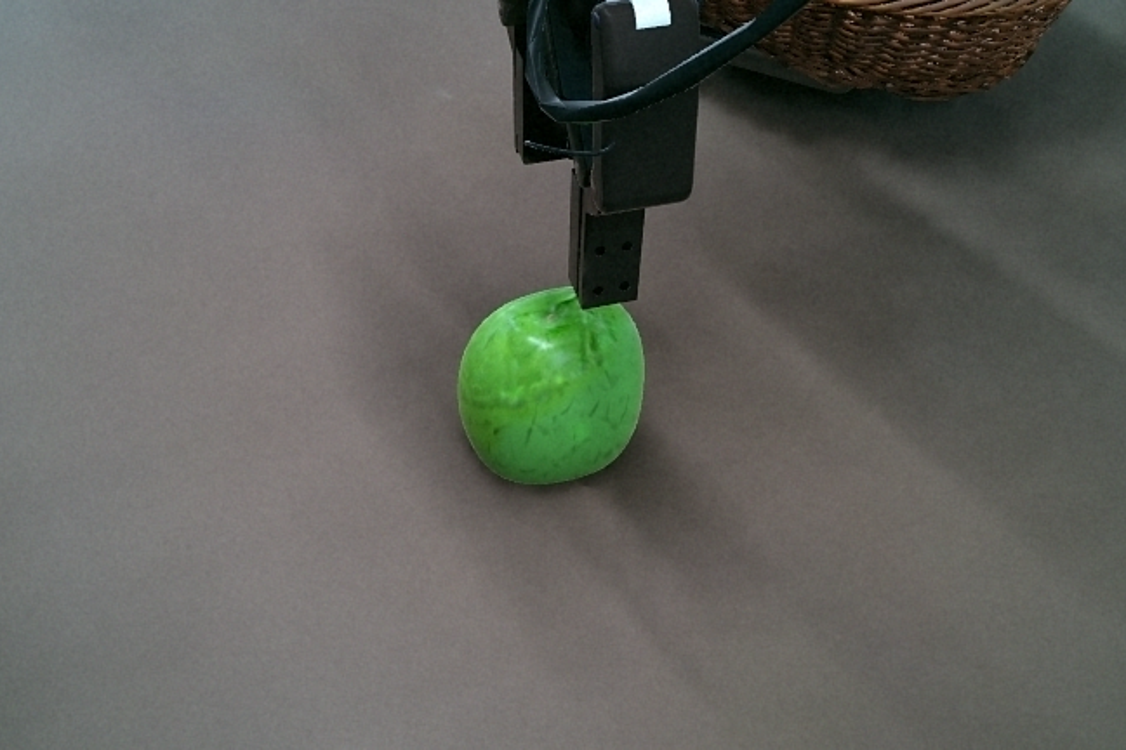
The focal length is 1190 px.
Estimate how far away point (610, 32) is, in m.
0.306
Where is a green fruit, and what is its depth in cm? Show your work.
Position in the image: (532, 405)
Edges: (551, 290), (551, 482)
Span in pixels = 482 - 290 = 192 px
Actual span ≈ 8.0 cm
Depth = focal length · actual span / span in pixels = 1190 · 8.0 / 192 = 49.6 cm
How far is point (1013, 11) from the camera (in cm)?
56.9
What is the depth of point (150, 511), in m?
0.491
